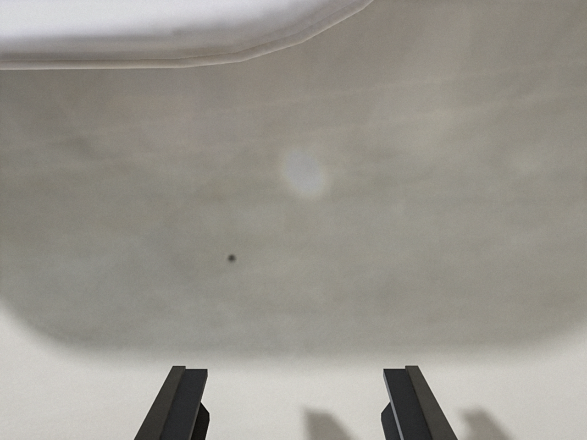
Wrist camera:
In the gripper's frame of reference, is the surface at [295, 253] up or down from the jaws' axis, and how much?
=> 3.2cm up
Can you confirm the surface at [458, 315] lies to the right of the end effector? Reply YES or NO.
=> YES
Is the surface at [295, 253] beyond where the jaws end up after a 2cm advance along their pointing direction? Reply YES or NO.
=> YES
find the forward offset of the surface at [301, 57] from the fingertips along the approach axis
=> 3.7cm
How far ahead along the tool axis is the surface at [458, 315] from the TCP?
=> 5.5cm
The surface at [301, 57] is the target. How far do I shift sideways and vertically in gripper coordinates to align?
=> 0.2cm right and 11.2cm up
